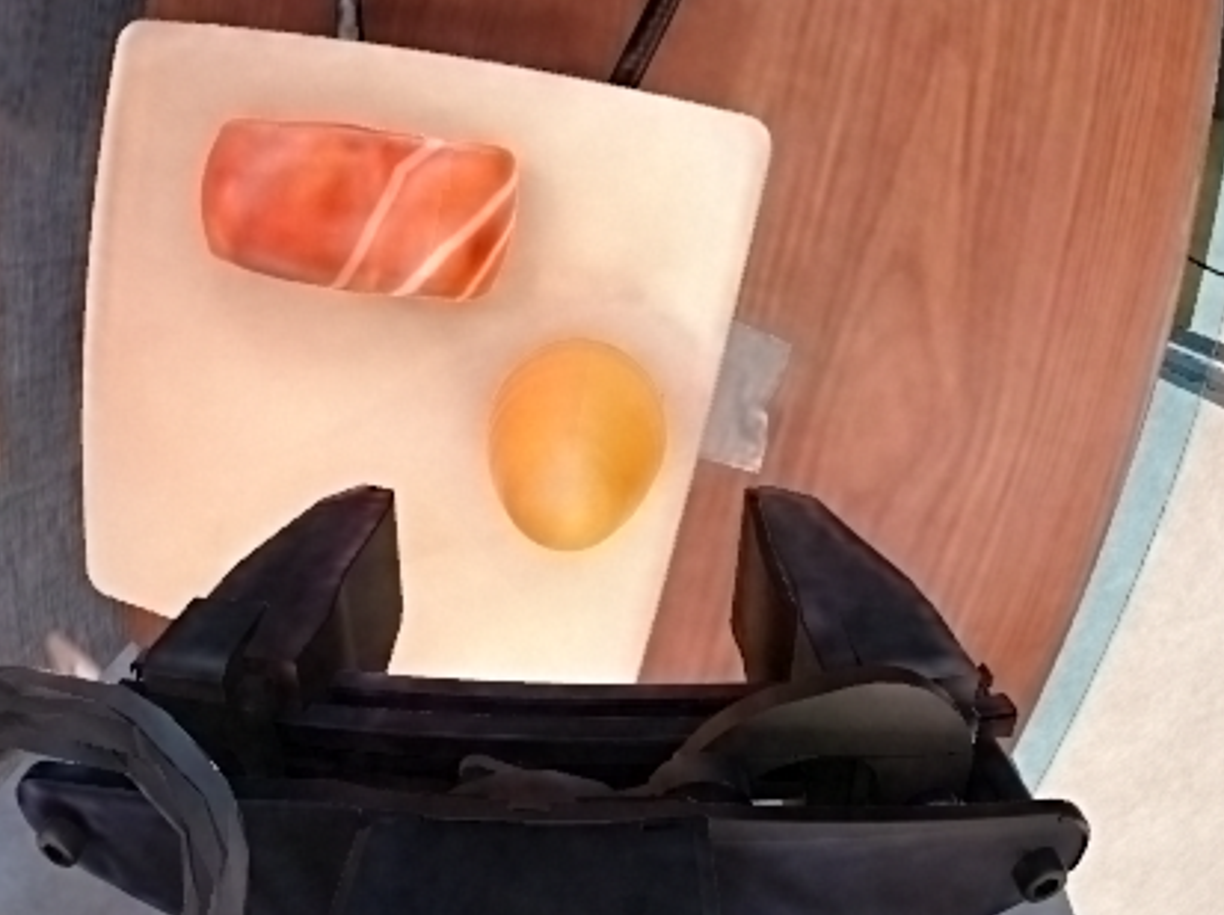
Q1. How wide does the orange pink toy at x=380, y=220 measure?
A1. Roughly 29 millimeters

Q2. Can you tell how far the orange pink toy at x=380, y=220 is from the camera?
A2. Roughly 136 millimeters

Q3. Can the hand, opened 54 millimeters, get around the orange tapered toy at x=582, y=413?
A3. Yes

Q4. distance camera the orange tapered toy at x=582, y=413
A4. Roughly 137 millimeters

